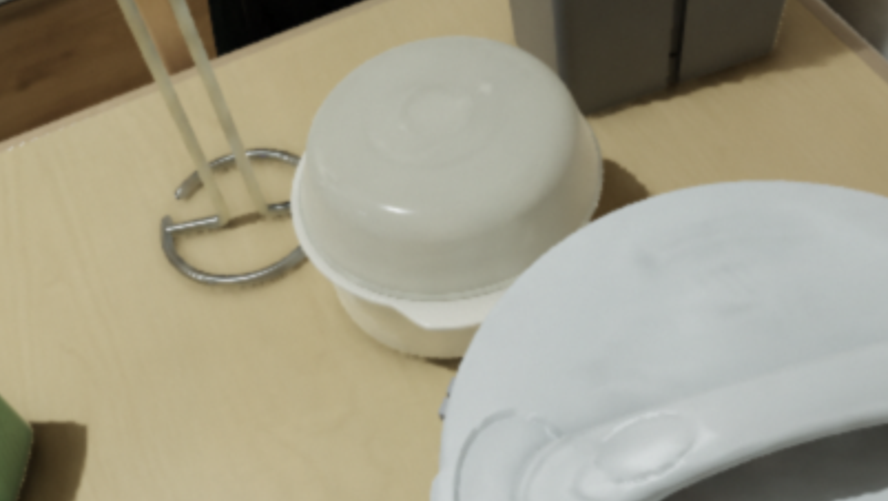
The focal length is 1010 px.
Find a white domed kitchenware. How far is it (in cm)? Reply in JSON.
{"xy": [450, 174], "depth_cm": 59.5}
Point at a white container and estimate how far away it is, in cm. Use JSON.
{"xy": [397, 320], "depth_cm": 65.4}
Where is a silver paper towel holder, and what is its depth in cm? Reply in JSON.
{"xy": [244, 165], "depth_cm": 73.3}
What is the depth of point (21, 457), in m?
0.67
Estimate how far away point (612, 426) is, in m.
0.36
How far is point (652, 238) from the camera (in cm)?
43.0
